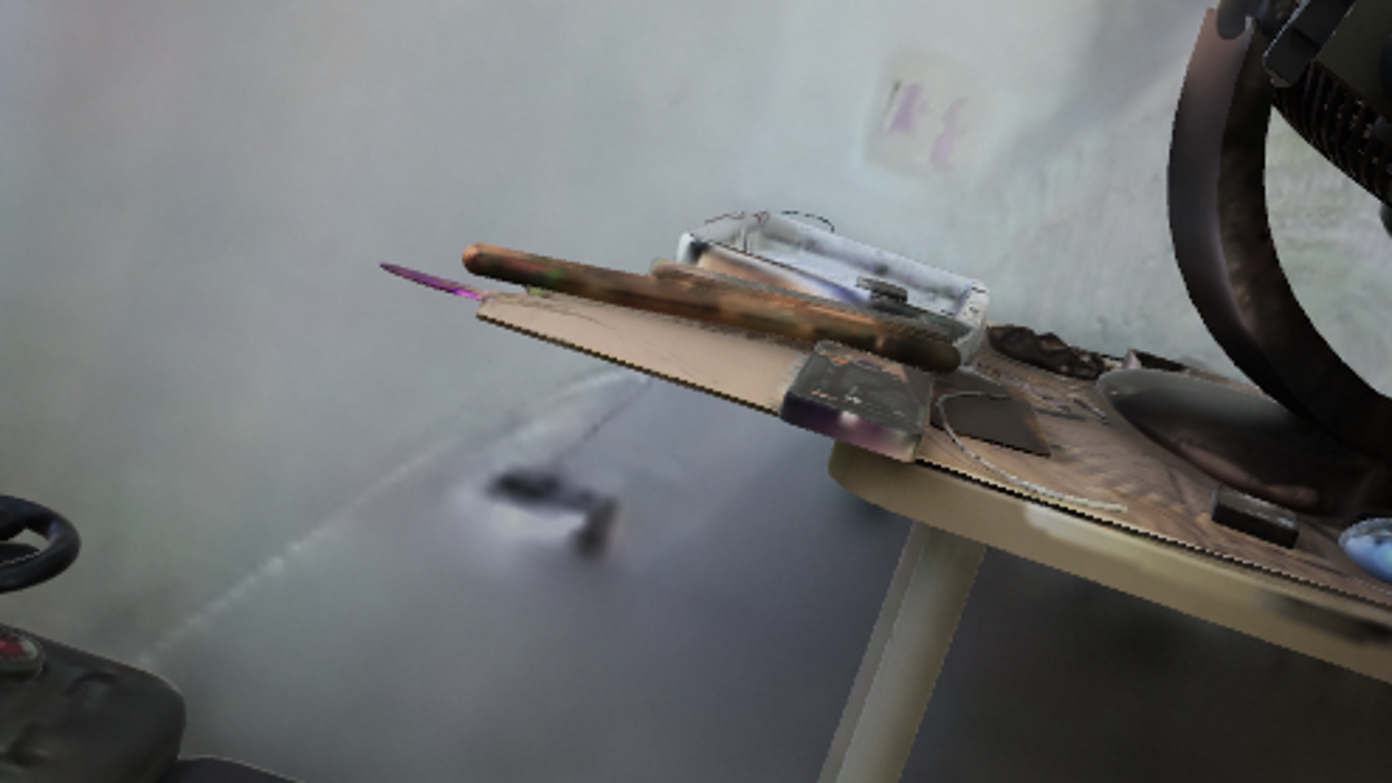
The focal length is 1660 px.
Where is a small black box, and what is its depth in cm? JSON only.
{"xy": [1286, 528], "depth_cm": 92.7}
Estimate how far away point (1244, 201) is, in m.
1.015
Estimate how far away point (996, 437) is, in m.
0.963
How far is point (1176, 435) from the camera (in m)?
1.049
